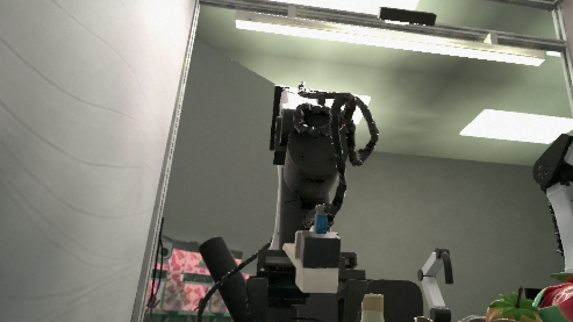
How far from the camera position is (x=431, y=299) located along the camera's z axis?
1.36 m

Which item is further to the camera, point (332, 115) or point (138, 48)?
point (138, 48)

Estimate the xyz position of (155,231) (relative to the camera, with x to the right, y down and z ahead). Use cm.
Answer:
(-31.3, 17.4, 96.6)

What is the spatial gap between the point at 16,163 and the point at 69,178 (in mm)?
116

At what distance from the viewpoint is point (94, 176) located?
655 millimetres

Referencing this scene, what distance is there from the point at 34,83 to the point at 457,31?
1.19 meters

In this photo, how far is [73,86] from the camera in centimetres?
57.0

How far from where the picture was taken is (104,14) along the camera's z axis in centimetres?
64.3

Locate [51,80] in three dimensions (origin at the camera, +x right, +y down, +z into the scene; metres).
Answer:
(-0.288, -0.098, 0.518)

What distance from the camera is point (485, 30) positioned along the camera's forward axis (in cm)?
125.8

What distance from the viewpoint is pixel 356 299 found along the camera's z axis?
369 mm

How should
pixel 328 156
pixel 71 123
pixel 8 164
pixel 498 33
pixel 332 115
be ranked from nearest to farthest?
1. pixel 332 115
2. pixel 328 156
3. pixel 8 164
4. pixel 71 123
5. pixel 498 33

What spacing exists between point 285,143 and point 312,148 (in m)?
0.10

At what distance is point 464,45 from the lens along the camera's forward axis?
119.4 cm

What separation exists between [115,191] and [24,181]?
0.27 metres

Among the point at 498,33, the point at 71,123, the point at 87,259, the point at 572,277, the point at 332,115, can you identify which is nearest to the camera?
the point at 332,115

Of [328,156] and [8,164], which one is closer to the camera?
[328,156]

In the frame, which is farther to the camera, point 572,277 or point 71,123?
point 71,123

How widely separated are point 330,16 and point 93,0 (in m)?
0.80

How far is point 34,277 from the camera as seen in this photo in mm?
512

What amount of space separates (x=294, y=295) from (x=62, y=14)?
1.716 feet

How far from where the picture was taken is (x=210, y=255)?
140.2 cm

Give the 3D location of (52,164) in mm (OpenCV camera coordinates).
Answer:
(-299, 6, 534)
